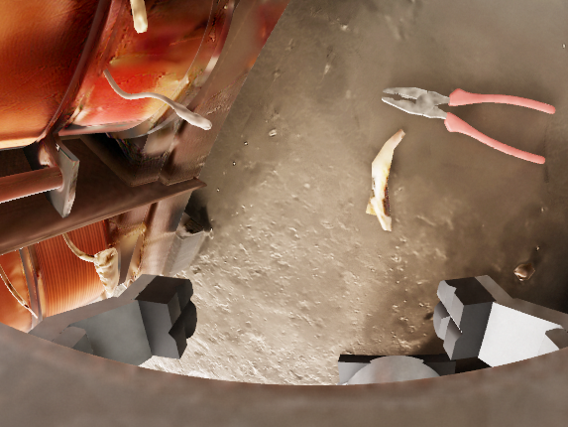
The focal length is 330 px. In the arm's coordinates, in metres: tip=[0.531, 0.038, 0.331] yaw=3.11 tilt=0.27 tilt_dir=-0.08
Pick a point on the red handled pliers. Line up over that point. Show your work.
Red handled pliers: pixel (422, 95)
Going straight down, the gripper lands at: (384, 167)
Gap right in the image: about 0.042 m
Gap up in the image: about 0.085 m
Image right, in the arm's axes = (cos(yaw), sin(yaw)) = (cos(3.11), sin(3.11)) = (-1.000, 0.032)
Image up, in the arm's axes = (-sin(yaw), cos(yaw)) = (-0.032, -1.000)
Move = gap right * image right + gap up * image up = 0.042 * (-1.000, 0.032) + 0.085 * (-0.032, -1.000) = (-0.045, -0.084) m
Goal = tip + move = (0.531, 0.038) + (-0.045, -0.084) = (0.486, -0.046) m
Length of the move = sqrt((-0.045)^2 + (-0.084)^2) = 0.095 m
Lined up already (within 0.02 m)? 0.095 >= 0.02, so no
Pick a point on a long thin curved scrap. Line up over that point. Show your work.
Long thin curved scrap: pixel (381, 195)
Going straight down, the gripper lands at: (384, 167)
Gap right in the image: about -0.003 m
Gap up in the image: about -0.034 m
Image right, in the arm's axes = (cos(yaw), sin(yaw)) = (cos(3.11), sin(3.11)) = (-1.000, 0.032)
Image up, in the arm's axes = (-sin(yaw), cos(yaw)) = (-0.032, -1.000)
Move = gap right * image right + gap up * image up = -0.003 * (-1.000, 0.032) + (-0.034) * (-0.032, -1.000) = (0.004, 0.034) m
Goal = tip + move = (0.531, 0.038) + (0.004, 0.034) = (0.535, 0.072) m
Length of the move = sqrt(0.004^2 + 0.034^2) = 0.034 m
Lined up already (within 0.02 m)? 0.034 >= 0.02, so no
